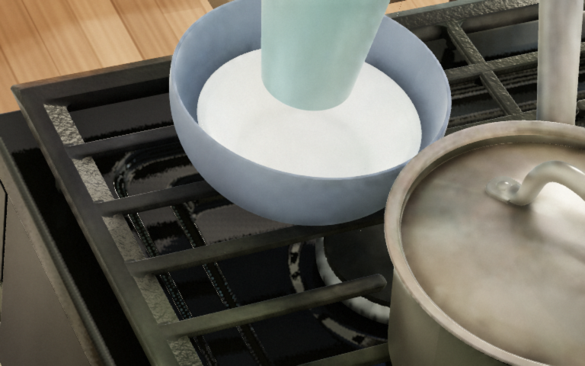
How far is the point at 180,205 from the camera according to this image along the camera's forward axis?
1389 mm

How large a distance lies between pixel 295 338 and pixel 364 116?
147 mm

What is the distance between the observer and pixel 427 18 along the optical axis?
1.47 metres

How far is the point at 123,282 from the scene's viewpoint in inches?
49.62

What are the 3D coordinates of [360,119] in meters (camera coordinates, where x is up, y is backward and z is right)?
(0.040, -1.369, 0.042)

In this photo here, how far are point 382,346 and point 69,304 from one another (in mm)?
193

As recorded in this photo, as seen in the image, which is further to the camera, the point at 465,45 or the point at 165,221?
the point at 465,45

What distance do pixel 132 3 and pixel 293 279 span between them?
5.228 feet

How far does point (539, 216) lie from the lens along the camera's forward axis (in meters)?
1.19

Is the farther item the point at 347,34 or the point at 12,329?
the point at 12,329

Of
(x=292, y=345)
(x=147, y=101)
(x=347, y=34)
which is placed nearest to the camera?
(x=347, y=34)

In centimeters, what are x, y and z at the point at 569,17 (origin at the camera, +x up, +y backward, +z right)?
(10.0, -132.0, 16.6)

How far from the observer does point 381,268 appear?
4.414 ft

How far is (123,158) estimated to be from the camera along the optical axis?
1.39 m

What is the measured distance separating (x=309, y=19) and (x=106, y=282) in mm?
210

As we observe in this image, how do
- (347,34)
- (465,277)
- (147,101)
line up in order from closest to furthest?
(465,277) < (347,34) < (147,101)

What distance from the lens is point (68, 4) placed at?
2.90m

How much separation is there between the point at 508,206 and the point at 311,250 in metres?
0.22

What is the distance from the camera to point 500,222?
3.876ft

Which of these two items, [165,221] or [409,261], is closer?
[409,261]

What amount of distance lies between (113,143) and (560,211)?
29.9 cm

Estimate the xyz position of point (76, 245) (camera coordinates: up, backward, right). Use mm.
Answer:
(-38, -1329, -131)

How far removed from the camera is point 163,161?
4.601 feet
